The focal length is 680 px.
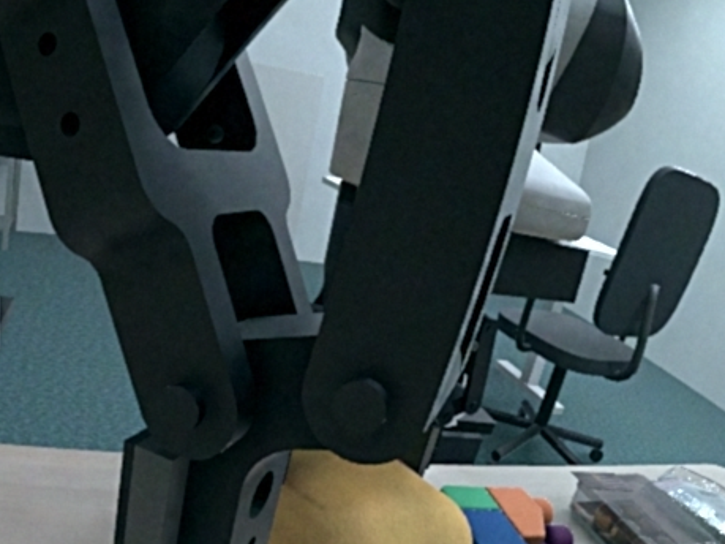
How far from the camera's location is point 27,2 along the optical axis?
6.0 cm

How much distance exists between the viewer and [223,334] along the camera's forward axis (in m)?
0.065

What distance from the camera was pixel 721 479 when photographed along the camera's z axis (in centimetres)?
70.8

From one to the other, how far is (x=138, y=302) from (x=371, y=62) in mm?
249

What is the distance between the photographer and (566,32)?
354 mm

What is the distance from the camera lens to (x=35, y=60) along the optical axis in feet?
0.198

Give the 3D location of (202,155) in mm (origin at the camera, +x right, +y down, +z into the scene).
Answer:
(-17, -13, 70)

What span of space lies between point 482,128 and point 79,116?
37 millimetres

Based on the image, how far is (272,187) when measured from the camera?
8.5 cm

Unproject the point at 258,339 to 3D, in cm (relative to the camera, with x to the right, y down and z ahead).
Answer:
(-1.1, 0.7, 6.8)

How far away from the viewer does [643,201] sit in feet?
6.103

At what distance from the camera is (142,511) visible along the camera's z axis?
71 mm

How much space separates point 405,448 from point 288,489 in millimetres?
292

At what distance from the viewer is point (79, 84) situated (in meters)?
0.059

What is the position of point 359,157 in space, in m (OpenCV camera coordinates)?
(0.000, -0.051, 0.300)
